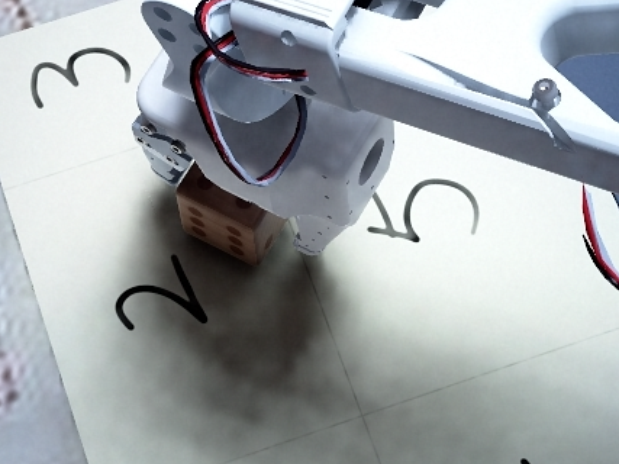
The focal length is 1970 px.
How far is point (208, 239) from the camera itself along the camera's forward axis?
640mm

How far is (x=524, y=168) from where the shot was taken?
653 millimetres

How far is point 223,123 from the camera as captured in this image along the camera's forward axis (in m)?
0.54

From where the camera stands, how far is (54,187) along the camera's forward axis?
0.66 metres

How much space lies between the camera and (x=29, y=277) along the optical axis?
644 millimetres

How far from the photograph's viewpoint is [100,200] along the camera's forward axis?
65.3cm

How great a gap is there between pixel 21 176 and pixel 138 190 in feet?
0.13

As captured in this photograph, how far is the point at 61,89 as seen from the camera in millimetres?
672

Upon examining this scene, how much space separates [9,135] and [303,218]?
0.418ft

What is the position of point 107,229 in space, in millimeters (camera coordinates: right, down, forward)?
(-66, -1, 648)

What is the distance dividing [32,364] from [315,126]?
0.483ft

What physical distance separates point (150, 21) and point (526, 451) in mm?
206

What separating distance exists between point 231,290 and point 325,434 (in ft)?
0.19

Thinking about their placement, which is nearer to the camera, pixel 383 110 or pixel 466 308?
pixel 383 110

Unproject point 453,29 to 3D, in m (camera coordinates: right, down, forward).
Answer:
(0.033, -0.046, 0.449)

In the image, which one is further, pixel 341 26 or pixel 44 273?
pixel 44 273

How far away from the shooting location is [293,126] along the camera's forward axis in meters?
0.54

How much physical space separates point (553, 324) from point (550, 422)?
0.110 ft

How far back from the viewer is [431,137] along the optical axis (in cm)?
66.0

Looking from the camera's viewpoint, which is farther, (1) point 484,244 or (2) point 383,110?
(1) point 484,244

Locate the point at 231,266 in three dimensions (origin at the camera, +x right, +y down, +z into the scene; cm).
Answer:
(-2.5, 1.1, 64.1)
